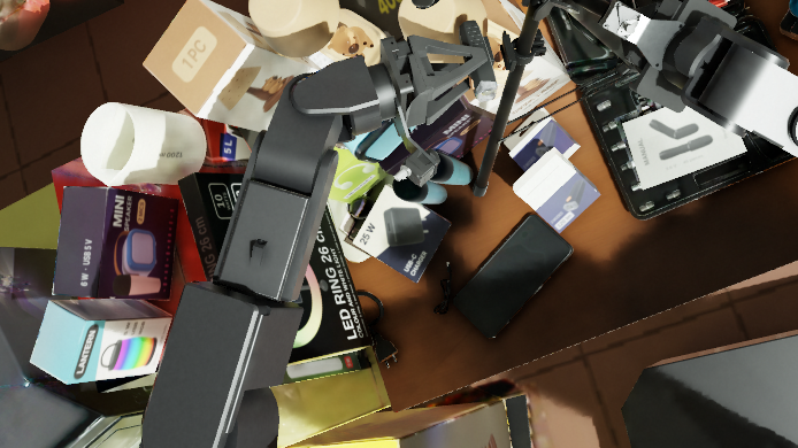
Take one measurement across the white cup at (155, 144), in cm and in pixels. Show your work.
True size ≈ 16.2 cm
Endpoints: (80, 144), (205, 144)
Size in the image = 205 − 80 = 125 px
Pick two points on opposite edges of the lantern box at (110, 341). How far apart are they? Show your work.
True size ≈ 16.9 cm
Endpoints: (35, 341), (164, 341)
Size in the image = 164 − 35 = 129 px
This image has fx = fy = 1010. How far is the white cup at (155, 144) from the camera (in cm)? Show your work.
Distance from the camera = focal length × true size / size in the image = 1010 × 16.2 / 125 = 130.9 cm
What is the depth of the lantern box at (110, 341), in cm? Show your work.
Distance from the camera = focal length × true size / size in the image = 1010 × 16.9 / 129 = 132.3 cm
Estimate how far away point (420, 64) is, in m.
0.987
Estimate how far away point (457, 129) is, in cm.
131.2
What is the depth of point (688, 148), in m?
1.279
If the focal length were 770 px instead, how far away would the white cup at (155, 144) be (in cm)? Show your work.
Distance from the camera = focal length × true size / size in the image = 770 × 16.2 / 125 = 99.8 cm
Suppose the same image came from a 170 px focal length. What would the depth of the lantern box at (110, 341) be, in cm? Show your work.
Distance from the camera = focal length × true size / size in the image = 170 × 16.9 / 129 = 22.3 cm
